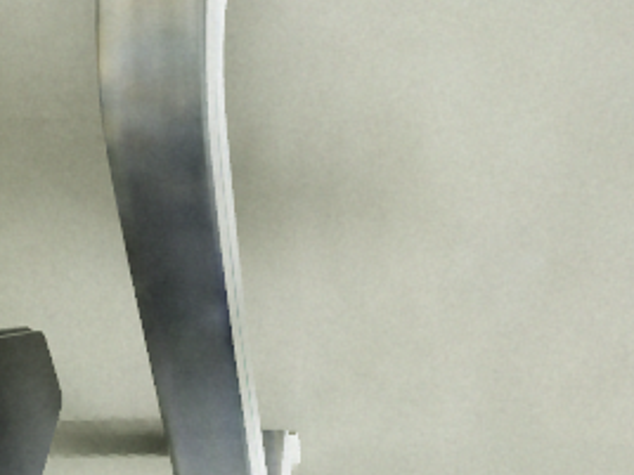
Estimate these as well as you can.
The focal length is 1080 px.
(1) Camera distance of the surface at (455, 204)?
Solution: around 13.2cm
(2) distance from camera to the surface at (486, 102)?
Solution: around 12.2cm
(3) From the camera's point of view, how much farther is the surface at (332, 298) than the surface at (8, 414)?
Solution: around 3.6cm
